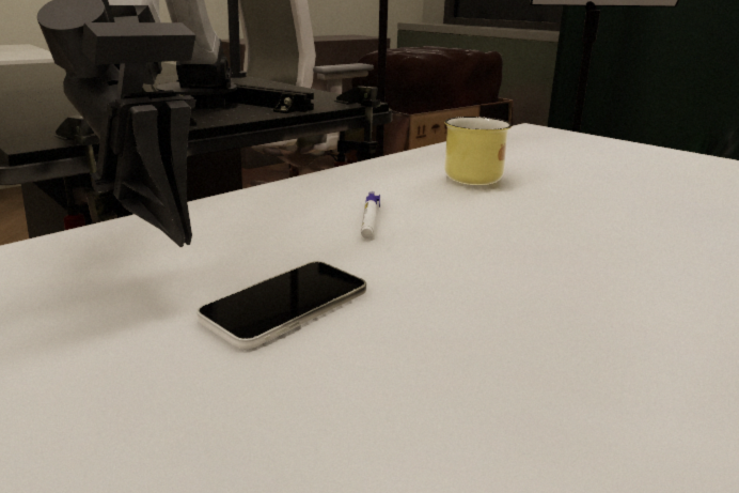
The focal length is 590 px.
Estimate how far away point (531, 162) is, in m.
1.01
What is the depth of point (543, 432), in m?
0.38
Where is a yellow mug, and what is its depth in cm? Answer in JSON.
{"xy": [485, 138], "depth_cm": 84.1}
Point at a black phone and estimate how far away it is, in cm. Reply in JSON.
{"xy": [262, 305], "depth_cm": 51.0}
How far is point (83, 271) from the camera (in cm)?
59.2
